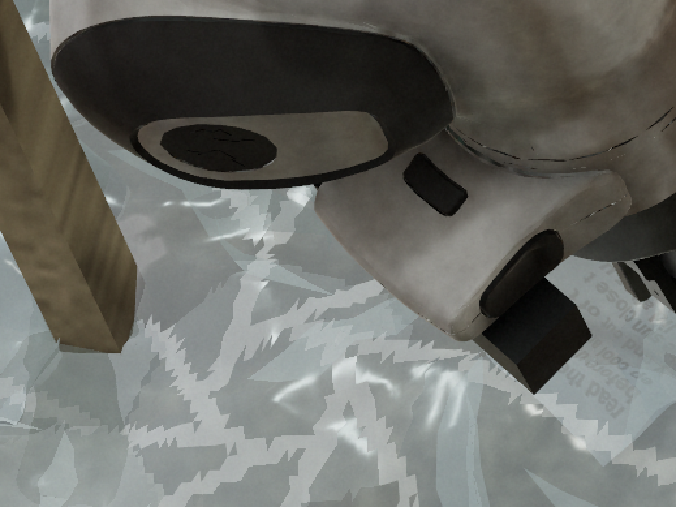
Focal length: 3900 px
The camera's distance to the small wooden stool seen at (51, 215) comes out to 1.357 m.
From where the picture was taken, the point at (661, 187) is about 1.138 m away.
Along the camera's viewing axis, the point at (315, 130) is 1.066 m out.
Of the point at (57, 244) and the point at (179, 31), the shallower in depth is the point at (179, 31).
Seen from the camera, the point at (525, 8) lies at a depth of 1.028 m.
